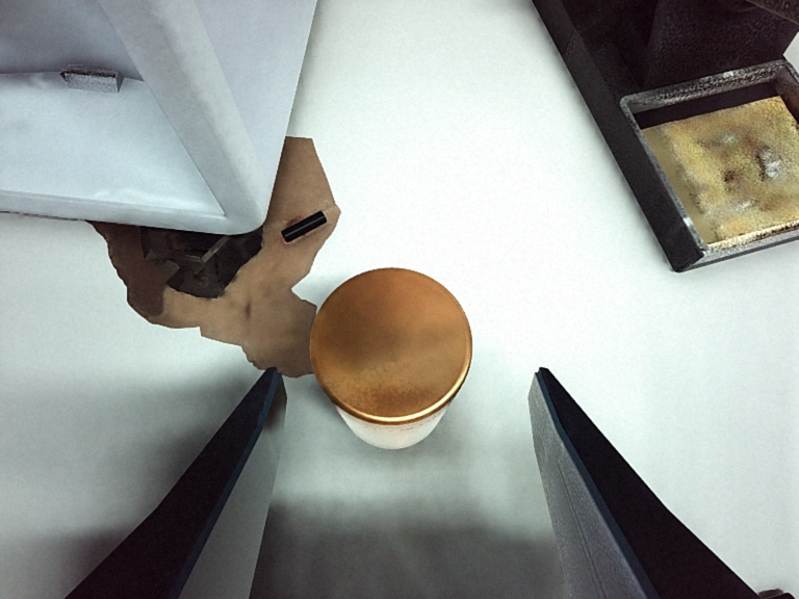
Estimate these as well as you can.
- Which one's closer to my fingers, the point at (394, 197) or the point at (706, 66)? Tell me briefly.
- Looks like the point at (394, 197).
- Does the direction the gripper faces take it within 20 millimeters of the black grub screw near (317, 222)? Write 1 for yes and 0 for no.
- 0
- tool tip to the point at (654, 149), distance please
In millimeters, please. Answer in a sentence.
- That's about 129 millimeters.
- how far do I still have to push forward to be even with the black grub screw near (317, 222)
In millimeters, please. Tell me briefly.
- 73 millimeters forward.
